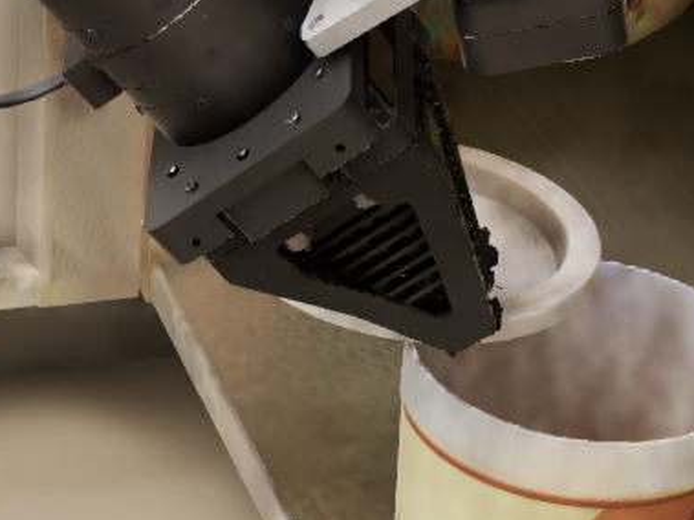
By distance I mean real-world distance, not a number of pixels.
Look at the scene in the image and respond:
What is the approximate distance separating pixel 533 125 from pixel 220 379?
269 mm

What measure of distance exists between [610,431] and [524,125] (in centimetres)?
33.8

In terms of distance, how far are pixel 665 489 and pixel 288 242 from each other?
0.538 ft

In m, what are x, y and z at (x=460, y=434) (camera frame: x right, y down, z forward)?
(0.034, 0.052, 0.777)

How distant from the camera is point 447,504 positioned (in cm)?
79.3

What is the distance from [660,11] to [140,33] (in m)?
0.63

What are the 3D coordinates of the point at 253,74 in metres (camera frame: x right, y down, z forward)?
(-0.023, -0.046, 0.652)

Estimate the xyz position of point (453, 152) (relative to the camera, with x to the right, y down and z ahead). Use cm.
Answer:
(2.9, -2.9, 70.9)

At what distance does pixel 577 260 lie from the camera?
0.75 meters

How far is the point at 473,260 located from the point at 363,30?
0.08 metres

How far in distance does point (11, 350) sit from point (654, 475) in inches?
19.48

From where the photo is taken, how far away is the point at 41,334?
1.20m

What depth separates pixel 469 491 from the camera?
78.4 centimetres

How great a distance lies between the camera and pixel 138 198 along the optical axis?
1041 mm

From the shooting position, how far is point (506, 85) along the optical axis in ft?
4.03

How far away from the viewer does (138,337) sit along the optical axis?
1217 millimetres

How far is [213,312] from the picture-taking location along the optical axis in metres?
1.03

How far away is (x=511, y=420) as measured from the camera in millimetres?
879
